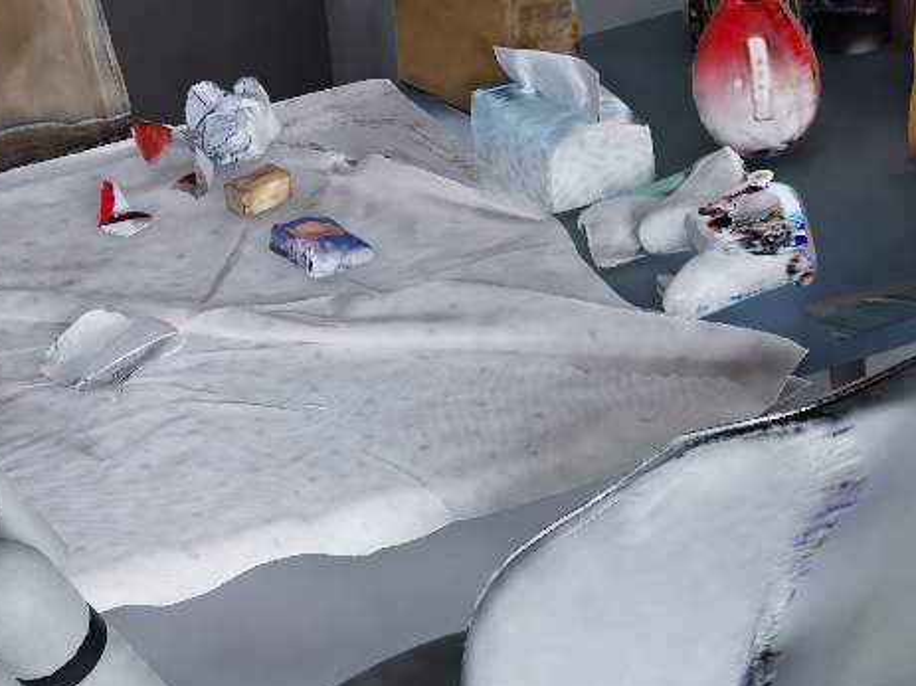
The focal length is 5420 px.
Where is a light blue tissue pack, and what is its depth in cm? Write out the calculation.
Location: (602, 145)
Edge pixels: (504, 183), (603, 85)
Span in pixels = sqrt((603 - 504)^2 + (183 - 85)^2) = 139 px
Real span: about 11.1 cm
Distance from the camera = focal length * real span / span in pixels = 5420 * 11.1 / 139 = 432.8 cm
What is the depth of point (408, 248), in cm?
410.3
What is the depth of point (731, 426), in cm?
348.5
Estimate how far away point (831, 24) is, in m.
4.376
